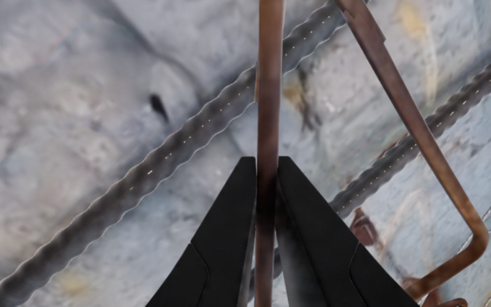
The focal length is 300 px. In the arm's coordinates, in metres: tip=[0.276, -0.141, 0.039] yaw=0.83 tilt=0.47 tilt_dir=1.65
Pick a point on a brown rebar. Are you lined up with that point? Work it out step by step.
Brown rebar: pixel (346, 201)
Where the gripper would land: (221, 128)
Gap right in the picture ≈ 0.056 m
Gap up in the picture ≈ -0.036 m
Picture right, in the arm's axes = (cos(yaw), sin(yaw)) = (cos(0.83), sin(0.83)) = (0.675, 0.738)
Picture up, in the arm's axes = (-sin(yaw), cos(yaw)) = (-0.738, 0.675)
Move = gap right × picture right + gap up × picture up = 0.056 × (0.675, 0.738) + (-0.036) × (-0.738, 0.675) = (0.064, 0.017) m
Goal = tip + move = (0.276, -0.141) + (0.064, 0.017) = (0.340, -0.124) m
Distance to move = √(0.064² + 0.017²) = 0.066 m
Lined up (within 0.02 m)? 0.066 ≥ 0.02, so no
